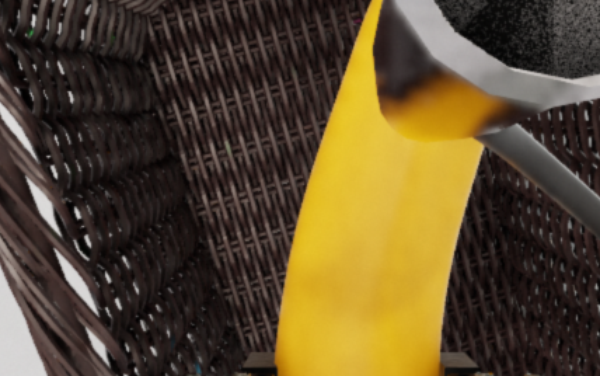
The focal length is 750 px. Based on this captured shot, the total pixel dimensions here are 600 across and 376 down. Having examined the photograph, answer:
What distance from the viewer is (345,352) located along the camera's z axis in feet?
0.530

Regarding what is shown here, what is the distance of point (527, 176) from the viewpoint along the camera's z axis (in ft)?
0.220

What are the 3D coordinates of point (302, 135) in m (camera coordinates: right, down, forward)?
(0.001, -0.020, 0.294)

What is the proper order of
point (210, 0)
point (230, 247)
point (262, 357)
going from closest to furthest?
point (262, 357) < point (210, 0) < point (230, 247)

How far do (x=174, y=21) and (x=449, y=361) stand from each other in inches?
6.62

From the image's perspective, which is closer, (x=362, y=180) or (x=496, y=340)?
(x=362, y=180)

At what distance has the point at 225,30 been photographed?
0.283 metres

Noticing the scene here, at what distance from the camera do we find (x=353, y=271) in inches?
6.25

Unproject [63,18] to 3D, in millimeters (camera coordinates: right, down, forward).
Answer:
(-69, -50, 223)

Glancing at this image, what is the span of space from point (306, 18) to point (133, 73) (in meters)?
0.068

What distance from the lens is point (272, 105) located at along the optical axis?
11.41 inches

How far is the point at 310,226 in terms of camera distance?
162 millimetres

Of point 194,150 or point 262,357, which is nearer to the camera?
point 262,357

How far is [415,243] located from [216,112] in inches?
5.87

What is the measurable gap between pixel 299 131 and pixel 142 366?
11.0 centimetres

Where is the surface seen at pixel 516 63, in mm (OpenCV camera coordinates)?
(6, -3, 19)

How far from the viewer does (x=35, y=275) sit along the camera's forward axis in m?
0.202

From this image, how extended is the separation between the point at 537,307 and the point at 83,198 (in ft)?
0.621

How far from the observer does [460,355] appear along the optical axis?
7.14 inches

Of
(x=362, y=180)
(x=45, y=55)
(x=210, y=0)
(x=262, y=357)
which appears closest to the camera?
(x=362, y=180)

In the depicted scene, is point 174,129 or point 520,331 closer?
point 174,129

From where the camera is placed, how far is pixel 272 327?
31.4cm

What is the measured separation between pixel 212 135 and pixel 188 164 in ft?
0.048
